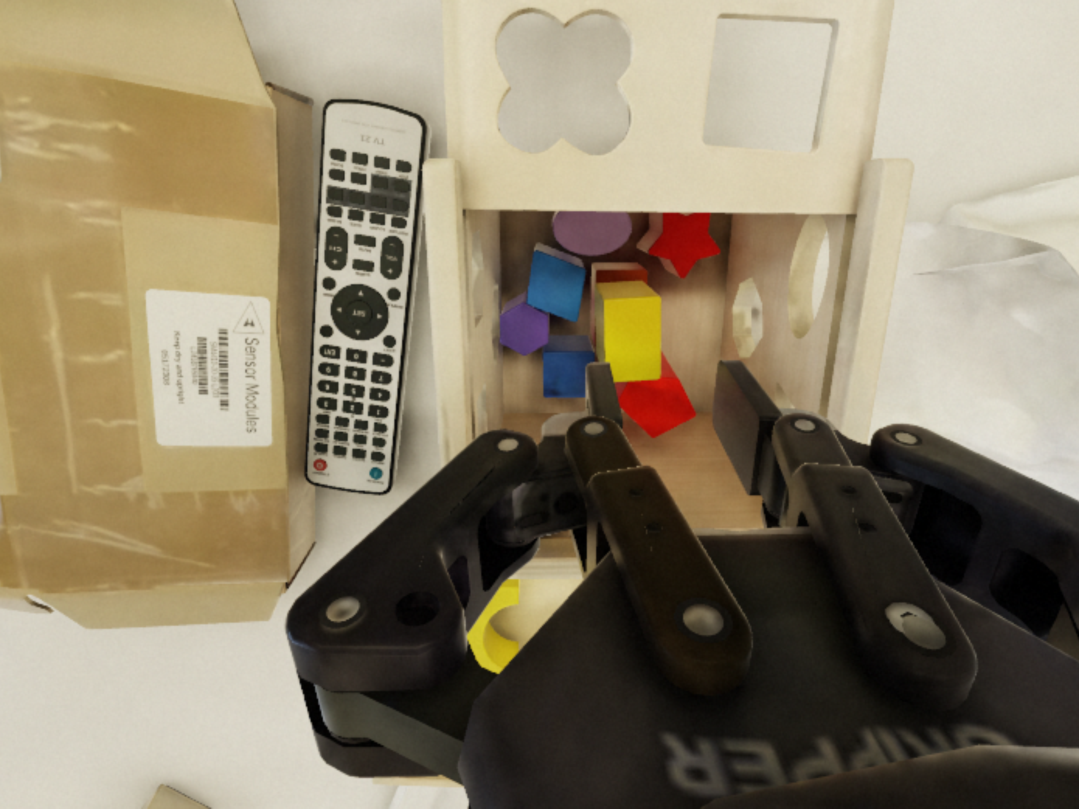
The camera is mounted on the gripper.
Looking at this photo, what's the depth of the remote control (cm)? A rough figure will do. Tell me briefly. Close to 28 cm.
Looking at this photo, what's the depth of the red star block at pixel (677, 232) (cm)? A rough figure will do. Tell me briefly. Close to 26 cm.
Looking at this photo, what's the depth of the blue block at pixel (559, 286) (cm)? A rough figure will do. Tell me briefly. Close to 26 cm.
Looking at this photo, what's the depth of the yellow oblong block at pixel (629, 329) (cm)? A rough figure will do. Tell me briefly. Close to 24 cm.
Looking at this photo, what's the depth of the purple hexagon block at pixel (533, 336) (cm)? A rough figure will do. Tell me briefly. Close to 27 cm.
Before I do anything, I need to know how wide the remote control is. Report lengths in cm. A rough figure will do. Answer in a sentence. I'd estimate 5 cm.
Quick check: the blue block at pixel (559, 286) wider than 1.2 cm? Yes.
